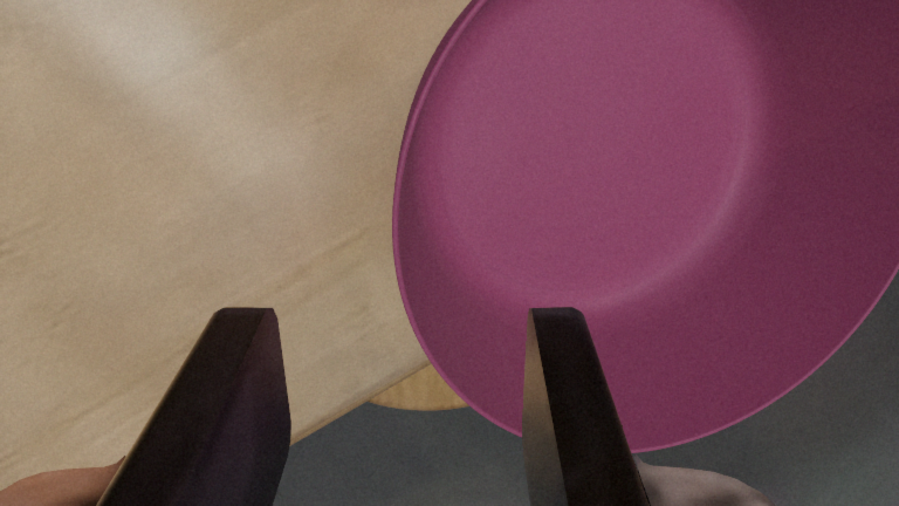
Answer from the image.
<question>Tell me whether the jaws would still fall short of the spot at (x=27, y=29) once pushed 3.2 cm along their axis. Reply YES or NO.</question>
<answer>YES</answer>
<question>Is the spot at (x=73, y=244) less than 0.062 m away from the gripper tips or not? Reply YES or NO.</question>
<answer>NO</answer>
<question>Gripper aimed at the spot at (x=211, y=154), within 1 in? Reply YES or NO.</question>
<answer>NO</answer>
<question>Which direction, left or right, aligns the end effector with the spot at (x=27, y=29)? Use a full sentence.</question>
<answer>Compared with the jaws, the spot at (x=27, y=29) is off to the left.</answer>
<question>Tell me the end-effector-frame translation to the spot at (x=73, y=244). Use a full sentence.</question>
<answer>The hand-frame displacement from the fingertips to the spot at (x=73, y=244) is 0.080 m to the left, 0.015 m down and 0.072 m forward.</answer>
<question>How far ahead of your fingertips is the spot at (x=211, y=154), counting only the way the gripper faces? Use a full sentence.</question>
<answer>To be level with the spot at (x=211, y=154), the gripper must still advance 0.080 m.</answer>
